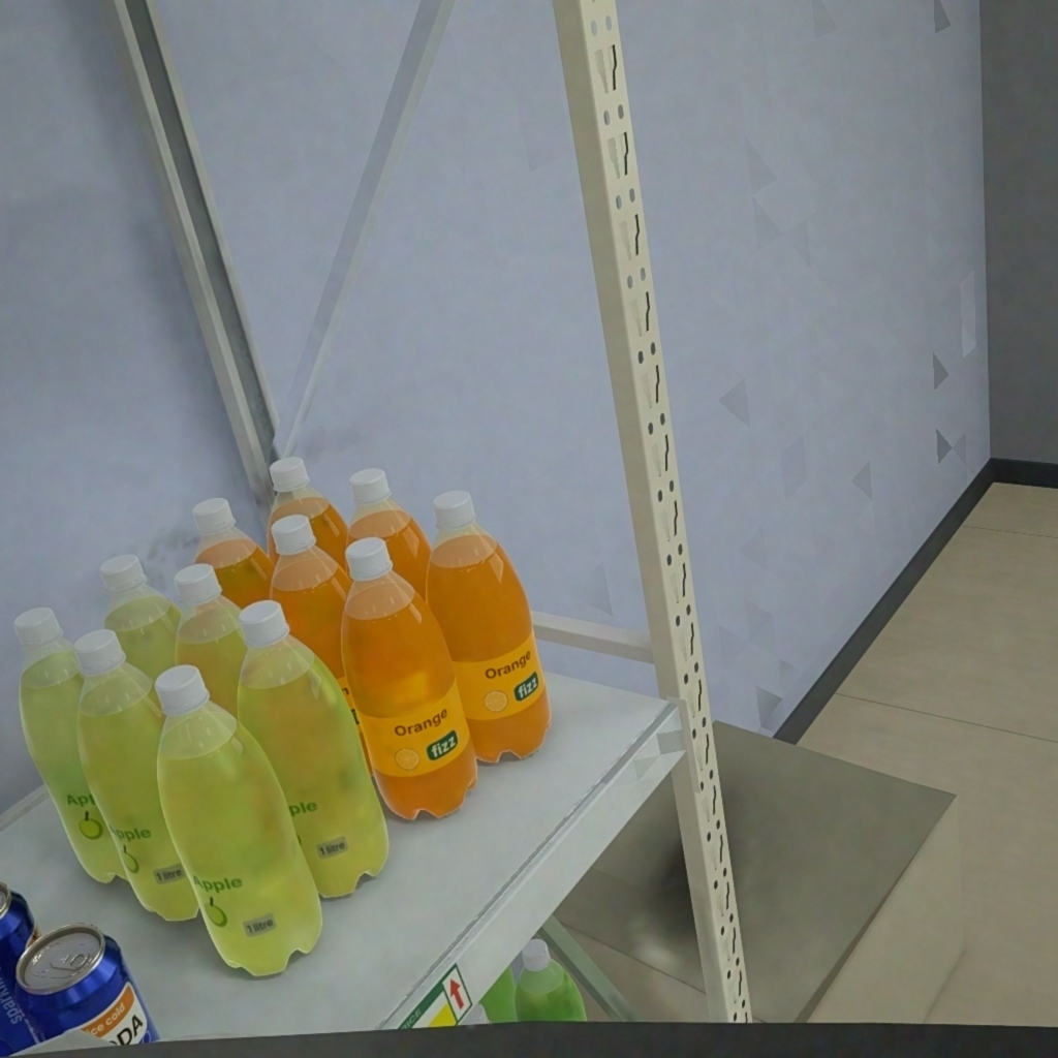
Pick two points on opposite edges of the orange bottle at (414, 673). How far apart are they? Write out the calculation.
Real size: about 8.2 cm
Edges: (349, 691), (452, 664)
Size in the image = sqrt((452 - 349)^2 + (691 - 664)^2) = 106 px
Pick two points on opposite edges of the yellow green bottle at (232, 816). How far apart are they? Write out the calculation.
Real size: about 7.8 cm
Edges: (171, 839), (284, 798)
Size in the image = sqrt((284 - 171)^2 + (839 - 798)^2) = 120 px
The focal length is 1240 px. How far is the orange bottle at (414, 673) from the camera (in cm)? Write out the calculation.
Depth = focal length * real size / size in the image = 1240 * 8.2 / 106 = 95.9 cm
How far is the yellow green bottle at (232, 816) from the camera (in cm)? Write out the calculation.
Depth = focal length * real size / size in the image = 1240 * 7.8 / 120 = 80.6 cm
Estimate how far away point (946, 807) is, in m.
1.844
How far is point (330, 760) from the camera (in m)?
0.883
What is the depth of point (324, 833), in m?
0.901
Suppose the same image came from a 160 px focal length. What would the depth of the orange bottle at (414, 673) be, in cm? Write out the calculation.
Depth = focal length * real size / size in the image = 160 * 8.2 / 106 = 12.4 cm
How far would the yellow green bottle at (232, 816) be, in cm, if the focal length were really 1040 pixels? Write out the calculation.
Depth = focal length * real size / size in the image = 1040 * 7.8 / 120 = 67.6 cm
